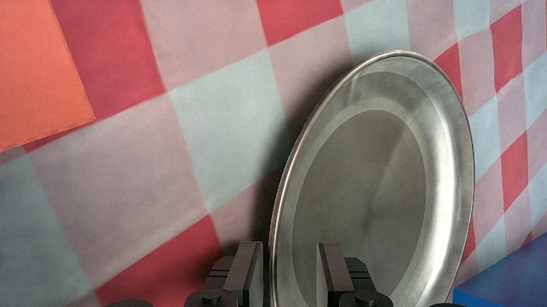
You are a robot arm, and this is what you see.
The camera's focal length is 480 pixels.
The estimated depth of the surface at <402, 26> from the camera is 20.7cm.
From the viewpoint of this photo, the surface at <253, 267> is 13.2cm away.
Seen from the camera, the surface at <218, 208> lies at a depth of 15.3cm.
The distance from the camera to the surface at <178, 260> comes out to 14.5cm.
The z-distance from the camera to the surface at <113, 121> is 12.4cm.
